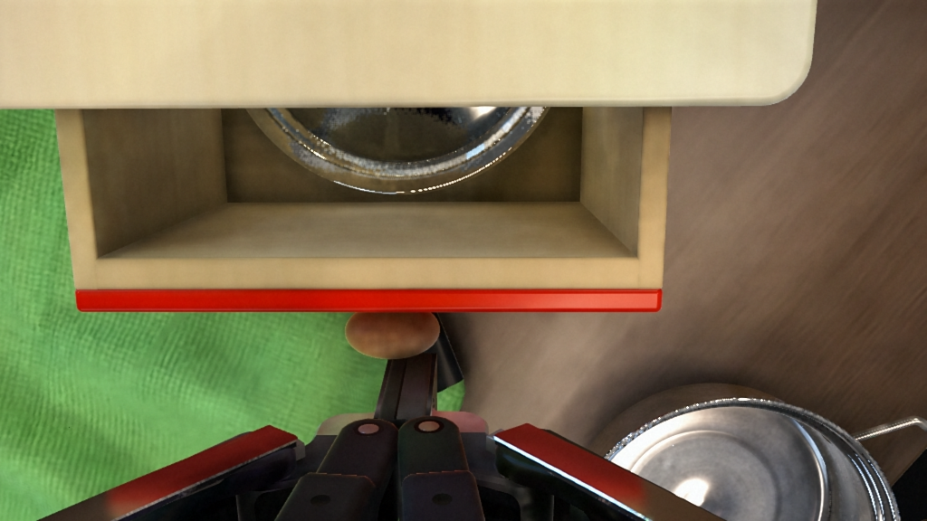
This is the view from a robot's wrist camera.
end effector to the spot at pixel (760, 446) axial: 2 in
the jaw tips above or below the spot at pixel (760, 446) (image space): Above
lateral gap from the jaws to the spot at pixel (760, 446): 4 in to the right
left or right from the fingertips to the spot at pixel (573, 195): Right
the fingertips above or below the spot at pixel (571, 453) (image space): Above
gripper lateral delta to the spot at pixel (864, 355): 6 in to the right
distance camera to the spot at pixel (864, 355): 10 in
